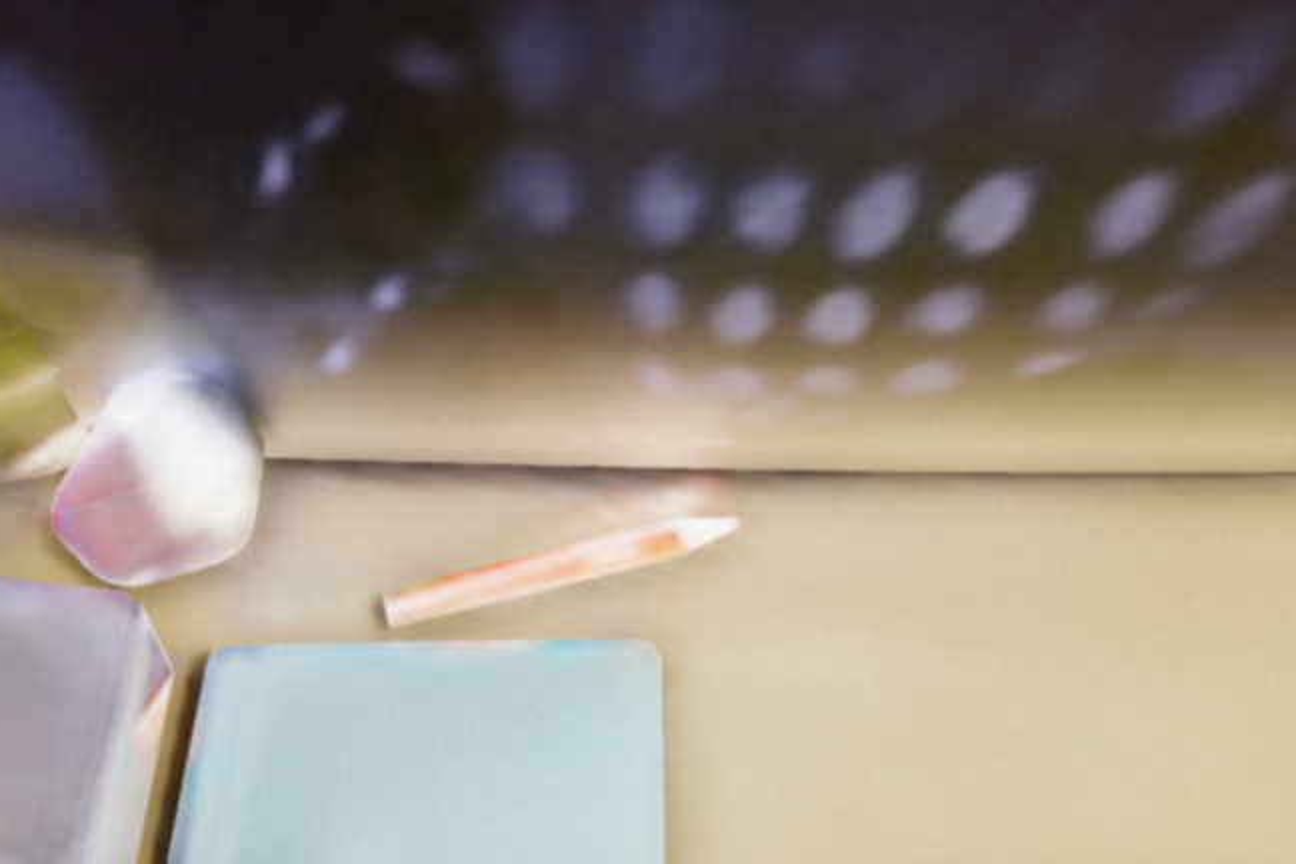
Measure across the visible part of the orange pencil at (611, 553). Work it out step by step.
True size ≈ 7.5 cm
Endpoints: (386, 609), (739, 522)
Apparent size = sqrt((739 - 386)^2 + (609 - 522)^2) = 364 px
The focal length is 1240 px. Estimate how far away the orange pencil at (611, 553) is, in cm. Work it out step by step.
Distance = focal length * true size / apparent size = 1240 * 7.5 / 364 = 25.5 cm
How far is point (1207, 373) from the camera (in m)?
0.226
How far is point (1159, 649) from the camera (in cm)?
25.1
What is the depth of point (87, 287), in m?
0.217
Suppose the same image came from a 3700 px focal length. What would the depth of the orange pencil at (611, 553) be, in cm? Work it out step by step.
Distance = focal length * true size / apparent size = 3700 * 7.5 / 364 = 76.2 cm
